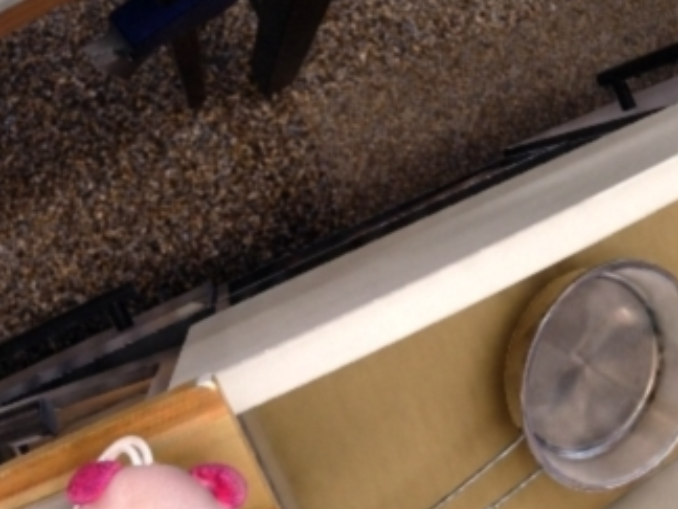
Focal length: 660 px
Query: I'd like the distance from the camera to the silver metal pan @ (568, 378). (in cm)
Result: Close to 27.9 cm.
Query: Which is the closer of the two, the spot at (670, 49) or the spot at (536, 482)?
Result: It looks like the spot at (536, 482) is nearer.
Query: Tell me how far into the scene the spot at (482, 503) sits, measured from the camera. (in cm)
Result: Roughly 27.7 cm from the viewpoint.
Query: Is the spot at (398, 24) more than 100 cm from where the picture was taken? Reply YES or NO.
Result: NO
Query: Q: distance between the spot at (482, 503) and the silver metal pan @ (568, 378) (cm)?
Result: I'd say 6.7 cm.
